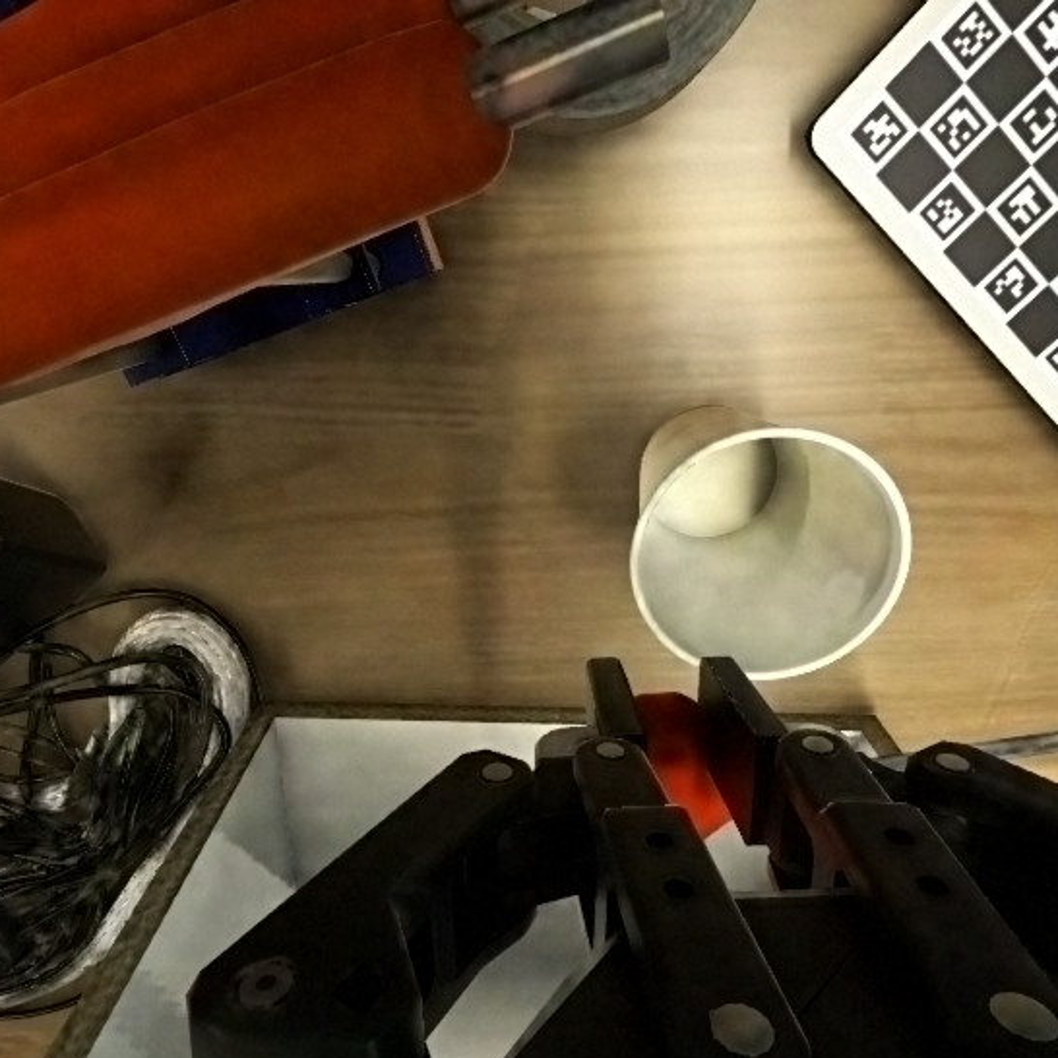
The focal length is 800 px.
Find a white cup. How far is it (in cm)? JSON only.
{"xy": [764, 516], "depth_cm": 35.3}
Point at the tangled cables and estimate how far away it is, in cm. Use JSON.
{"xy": [154, 731], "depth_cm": 40.7}
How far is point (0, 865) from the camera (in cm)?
44.1
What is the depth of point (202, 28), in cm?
11.5
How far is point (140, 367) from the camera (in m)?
0.271
